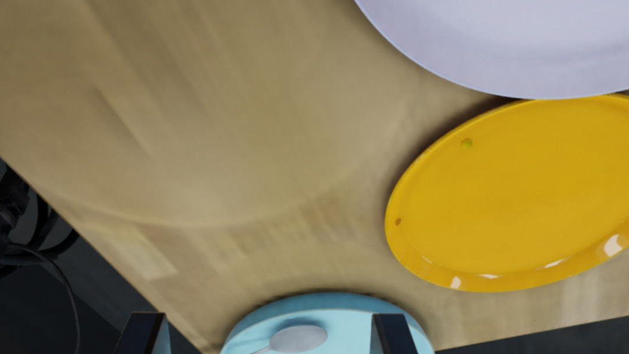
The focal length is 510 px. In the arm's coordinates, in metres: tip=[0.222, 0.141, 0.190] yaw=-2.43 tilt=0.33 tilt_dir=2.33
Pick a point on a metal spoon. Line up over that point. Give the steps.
Metal spoon: pixel (297, 343)
Going straight down, the gripper lands at: (274, 7)
Gap right in the picture ≈ 0.011 m
Gap up in the picture ≈ -0.298 m
Picture right, in the arm's axes = (cos(yaw), sin(yaw)) = (cos(-2.43), sin(-2.43)) = (-0.757, -0.653)
Picture up, in the arm's axes = (-sin(yaw), cos(yaw)) = (0.653, -0.757)
Move = gap right × picture right + gap up × picture up = 0.011 × (-0.757, -0.653) + (-0.298) × (0.653, -0.757) = (-0.203, 0.218) m
New position = tip + move = (0.222, 0.141) + (-0.203, 0.218) = (0.019, 0.359) m
Length of the move = √((-0.203)² + 0.218²) = 0.298 m
Lined up already (within 0.02 m)? 0.298 ≥ 0.02, so no
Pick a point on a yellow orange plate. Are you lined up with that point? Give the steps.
Yellow orange plate: pixel (496, 220)
Going straight down, the gripper lands at: (274, 7)
Gap right in the picture ≈ 0.143 m
Gap up in the picture ≈ -0.148 m
Picture right, in the arm's axes = (cos(yaw), sin(yaw)) = (cos(-2.43), sin(-2.43)) = (-0.757, -0.653)
Picture up, in the arm's axes = (-sin(yaw), cos(yaw)) = (0.653, -0.757)
Move = gap right × picture right + gap up × picture up = 0.143 × (-0.757, -0.653) + (-0.148) × (0.653, -0.757) = (-0.205, 0.019) m
New position = tip + move = (0.222, 0.141) + (-0.205, 0.019) = (0.017, 0.160) m
Length of the move = √((-0.205)² + 0.019²) = 0.206 m
Lined up (within 0.02 m)? 0.206 ≥ 0.02, so no
